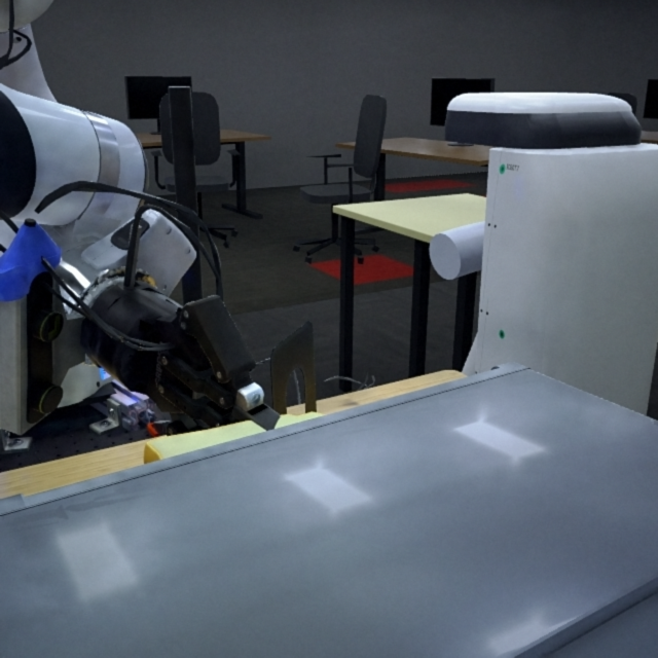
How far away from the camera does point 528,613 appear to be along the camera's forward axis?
0.796 feet

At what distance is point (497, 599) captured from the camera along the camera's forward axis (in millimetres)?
249

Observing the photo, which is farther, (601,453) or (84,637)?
(601,453)

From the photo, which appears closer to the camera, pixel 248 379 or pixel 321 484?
pixel 321 484

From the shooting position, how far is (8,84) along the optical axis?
0.887m

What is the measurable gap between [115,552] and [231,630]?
0.066m

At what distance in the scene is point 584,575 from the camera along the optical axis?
262 mm

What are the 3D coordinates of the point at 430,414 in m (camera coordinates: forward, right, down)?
(0.393, 0.056, 0.047)

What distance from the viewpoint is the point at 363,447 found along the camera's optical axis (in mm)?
356

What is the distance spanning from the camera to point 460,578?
0.260 metres

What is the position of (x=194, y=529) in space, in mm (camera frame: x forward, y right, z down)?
(289, -54, 81)

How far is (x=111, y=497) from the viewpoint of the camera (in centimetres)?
31.4

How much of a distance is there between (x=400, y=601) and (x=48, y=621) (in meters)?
0.119

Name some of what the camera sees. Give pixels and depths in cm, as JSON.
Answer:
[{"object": "black bookend", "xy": [282, 368], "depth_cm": 77.6}]

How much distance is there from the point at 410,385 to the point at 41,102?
664 mm

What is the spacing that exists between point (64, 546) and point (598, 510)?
0.716ft

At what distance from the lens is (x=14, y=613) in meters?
0.243

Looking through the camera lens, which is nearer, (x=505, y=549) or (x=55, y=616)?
(x=55, y=616)
